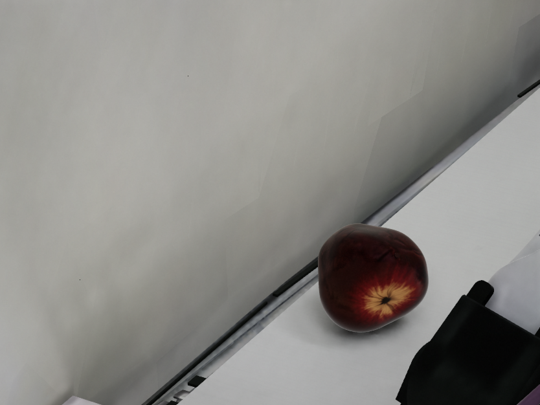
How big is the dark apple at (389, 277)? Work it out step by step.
True size ≈ 7.1 cm
Edges: (318, 277), (428, 277)
Size in the image = 428 − 318 = 110 px
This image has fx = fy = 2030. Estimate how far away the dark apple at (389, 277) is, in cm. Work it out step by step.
Distance from the camera = focal length × true size / size in the image = 2030 × 7.1 / 110 = 131.0 cm
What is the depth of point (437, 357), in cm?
101.6
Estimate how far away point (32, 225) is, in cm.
116.8
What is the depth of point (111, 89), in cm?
120.4
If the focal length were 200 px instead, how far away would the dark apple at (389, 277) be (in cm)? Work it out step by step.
Distance from the camera = focal length × true size / size in the image = 200 × 7.1 / 110 = 12.9 cm
